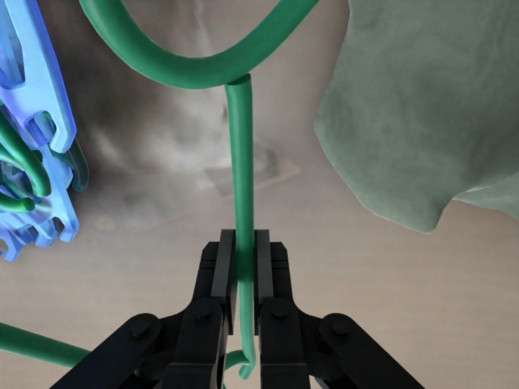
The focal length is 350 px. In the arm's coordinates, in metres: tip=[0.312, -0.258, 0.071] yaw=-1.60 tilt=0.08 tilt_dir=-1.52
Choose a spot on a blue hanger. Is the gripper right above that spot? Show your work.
Blue hanger: at (28, 24)
Where the gripper would land: (238, 142)
Gap right in the image ≈ -0.079 m
Gap up in the image ≈ 0.082 m
Image right, in the arm's axes = (cos(yaw), sin(yaw)) = (cos(-1.60), sin(-1.60)) = (-0.029, -1.000)
Image up, in the arm's axes = (-sin(yaw), cos(yaw)) = (1.000, -0.029)
Move = gap right × image right + gap up × image up = -0.079 × (-0.029, -1.000) + 0.082 × (1.000, -0.029) = (0.084, 0.077) m
Target = tip + move = (0.312, -0.258) + (0.084, 0.077) = (0.396, -0.181) m
Distance to move = √(0.084² + 0.077²) = 0.114 m
Lined up (within 0.02 m)? 0.114 ≥ 0.02, so no
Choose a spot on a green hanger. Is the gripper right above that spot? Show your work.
Green hanger: at (27, 161)
Where the gripper would land: (238, 142)
Gap right in the image ≈ -0.103 m
Gap up in the image ≈ 0.022 m, ignoring height (the point only appears below the landing spot because of the viewpoint)
Image right, in the arm's axes = (cos(yaw), sin(yaw)) = (cos(-1.60), sin(-1.60)) = (-0.029, -1.000)
Image up, in the arm's axes = (-sin(yaw), cos(yaw)) = (1.000, -0.029)
Move = gap right × image right + gap up × image up = -0.103 × (-0.029, -1.000) + 0.022 × (1.000, -0.029) = (0.025, 0.102) m
Target = tip + move = (0.312, -0.258) + (0.025, 0.102) = (0.337, -0.156) m
Distance to move = √(0.025² + 0.102²) = 0.105 m
Lined up (within 0.02 m)? 0.105 ≥ 0.02, so no
